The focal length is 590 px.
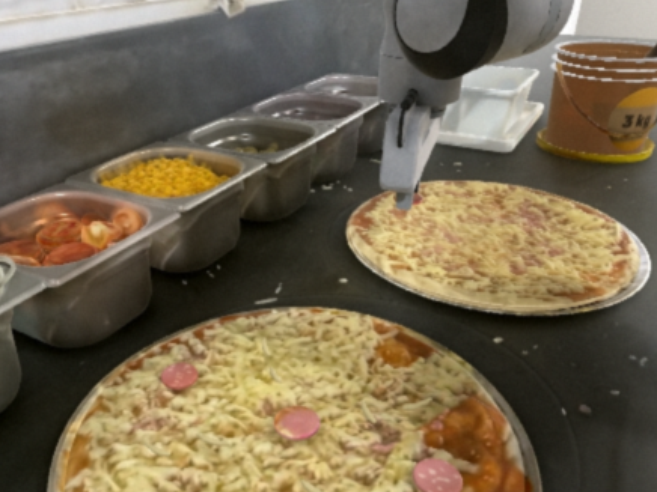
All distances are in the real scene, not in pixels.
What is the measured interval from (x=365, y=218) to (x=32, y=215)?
40.3 centimetres

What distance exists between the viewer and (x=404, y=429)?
43.9cm

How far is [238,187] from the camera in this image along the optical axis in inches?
26.78

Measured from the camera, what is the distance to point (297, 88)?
104.8 cm

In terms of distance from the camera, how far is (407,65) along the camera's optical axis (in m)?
0.608

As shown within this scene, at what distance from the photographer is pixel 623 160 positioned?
3.343 ft

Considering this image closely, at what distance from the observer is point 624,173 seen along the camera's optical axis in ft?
3.214

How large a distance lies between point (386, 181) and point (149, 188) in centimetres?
28.9

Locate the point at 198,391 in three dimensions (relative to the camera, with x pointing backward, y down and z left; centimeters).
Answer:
(-46.5, 11.9, 10.6)

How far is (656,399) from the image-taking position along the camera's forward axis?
502 millimetres

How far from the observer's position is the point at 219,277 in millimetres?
664

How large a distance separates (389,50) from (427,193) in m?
0.282

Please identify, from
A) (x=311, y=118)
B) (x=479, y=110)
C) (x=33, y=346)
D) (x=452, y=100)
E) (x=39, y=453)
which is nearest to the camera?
(x=39, y=453)

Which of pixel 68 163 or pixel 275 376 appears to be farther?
pixel 68 163

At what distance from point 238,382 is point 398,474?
0.503ft

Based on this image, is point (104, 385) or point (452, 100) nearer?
point (104, 385)

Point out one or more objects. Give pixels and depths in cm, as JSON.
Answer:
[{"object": "raw pizza", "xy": [528, 259], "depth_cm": 69.4}]

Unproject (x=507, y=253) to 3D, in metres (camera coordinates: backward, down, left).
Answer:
(-0.703, 0.010, -0.206)
